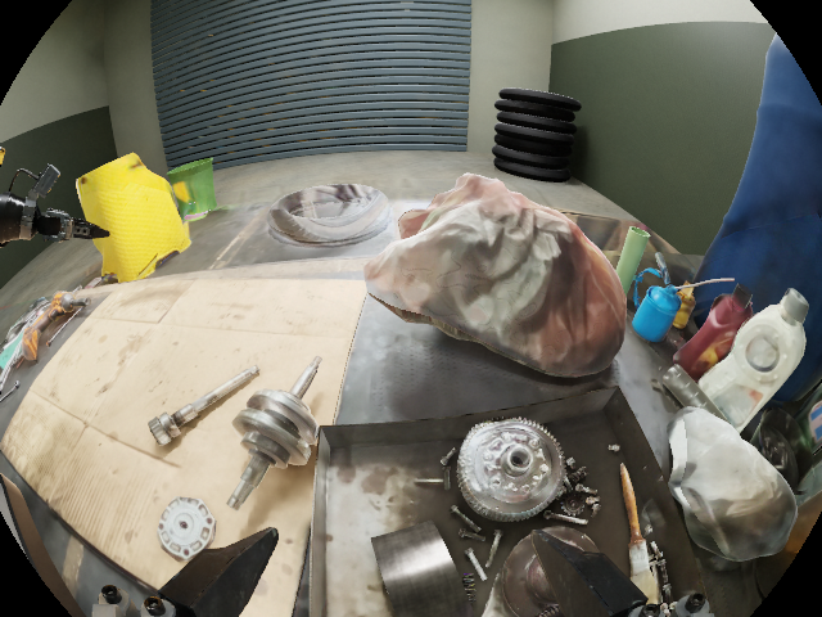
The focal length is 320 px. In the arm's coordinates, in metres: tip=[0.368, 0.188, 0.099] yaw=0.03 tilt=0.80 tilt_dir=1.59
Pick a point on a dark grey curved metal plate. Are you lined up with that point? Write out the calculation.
Dark grey curved metal plate: at (423, 570)
Going straight down, the gripper lands at: (407, 566)
Gap right in the picture ≈ 0.014 m
Gap up in the picture ≈ -0.003 m
Picture right, in the arm's axes = (cos(yaw), sin(yaw)) = (cos(0.03), sin(0.03)) = (1.000, 0.030)
Picture up, in the arm's axes = (-sin(yaw), cos(yaw)) = (-0.030, 1.000)
Move = gap right × picture right + gap up × picture up = 0.014 × (1.000, 0.030) + (-0.003) × (-0.030, 1.000) = (0.014, -0.003) m
Goal = tip + move = (0.368, 0.188) + (0.014, -0.003) = (0.382, 0.185) m
Length of the move = √(0.014² + (-0.003)²) = 0.014 m
Lined up (within 0.02 m)? 0.014 < 0.02, so yes
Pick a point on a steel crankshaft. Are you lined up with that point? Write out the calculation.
Steel crankshaft: at (288, 433)
Going straight down, the gripper lands at: (407, 566)
Gap right in the picture ≈ -0.114 m
Gap up in the picture ≈ 0.111 m
Picture right, in the arm's axes = (cos(yaw), sin(yaw)) = (cos(0.03), sin(0.03)) = (1.000, 0.030)
Picture up, in the arm's axes = (-sin(yaw), cos(yaw)) = (-0.030, 1.000)
Move = gap right × picture right + gap up × picture up = -0.114 × (1.000, 0.030) + 0.111 × (-0.030, 1.000) = (-0.117, 0.108) m
Goal = tip + move = (0.368, 0.188) + (-0.117, 0.108) = (0.251, 0.296) m
Length of the move = √((-0.117)² + 0.108²) = 0.159 m
Lined up (within 0.02 m)? 0.159 ≥ 0.02, so no
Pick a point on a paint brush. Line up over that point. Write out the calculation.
Paint brush: at (640, 572)
Going straight down, the gripper lands at: (407, 566)
Gap right in the picture ≈ 0.233 m
Gap up in the picture ≈ -0.054 m
Picture right, in the arm's axes = (cos(yaw), sin(yaw)) = (cos(0.03), sin(0.03)) = (1.000, 0.030)
Picture up, in the arm's axes = (-sin(yaw), cos(yaw)) = (-0.030, 1.000)
Move = gap right × picture right + gap up × picture up = 0.233 × (1.000, 0.030) + (-0.054) × (-0.030, 1.000) = (0.235, -0.047) m
Goal = tip + move = (0.368, 0.188) + (0.235, -0.047) = (0.603, 0.141) m
Length of the move = √(0.235² + (-0.047)²) = 0.240 m
Lined up before the move (within 0.02 m)? 0.240 ≥ 0.02, so no
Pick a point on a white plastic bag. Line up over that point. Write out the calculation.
White plastic bag: at (712, 487)
Going straight down, the gripper lands at: (407, 566)
Gap right in the picture ≈ 0.279 m
Gap up in the picture ≈ -0.004 m
Picture right, in the arm's axes = (cos(yaw), sin(yaw)) = (cos(0.03), sin(0.03)) = (1.000, 0.030)
Picture up, in the arm's axes = (-sin(yaw), cos(yaw)) = (-0.030, 1.000)
Move = gap right × picture right + gap up × picture up = 0.279 × (1.000, 0.030) + (-0.004) × (-0.030, 1.000) = (0.279, 0.004) m
Goal = tip + move = (0.368, 0.188) + (0.279, 0.004) = (0.647, 0.192) m
Length of the move = √(0.279² + 0.004²) = 0.279 m
Lined up before the move (within 0.02 m)? 0.279 ≥ 0.02, so no
